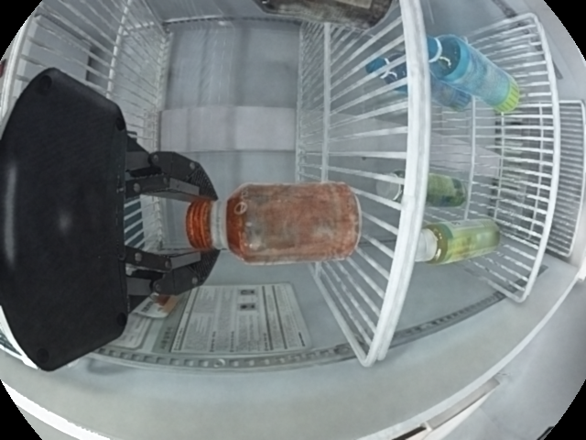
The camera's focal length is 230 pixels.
The blue bottle at (x=474, y=66) is farther from the camera than pixel (x=329, y=2) by 0.058 meters.
Pixel (x=311, y=346) is farther from the camera than pixel (x=89, y=328) by 0.160 meters.
Pixel (x=461, y=186) is farther from the camera than the white capped green bottle at (x=468, y=234) by 0.086 meters.
Pixel (x=244, y=202) is farther from the camera than pixel (x=164, y=267) by 0.044 meters.
The segment joining pixel (x=329, y=2) and the blue bottle at (x=474, y=66) has a length of 0.193 meters.
Pixel (x=332, y=13) lies at roughly 0.111 meters from the camera.
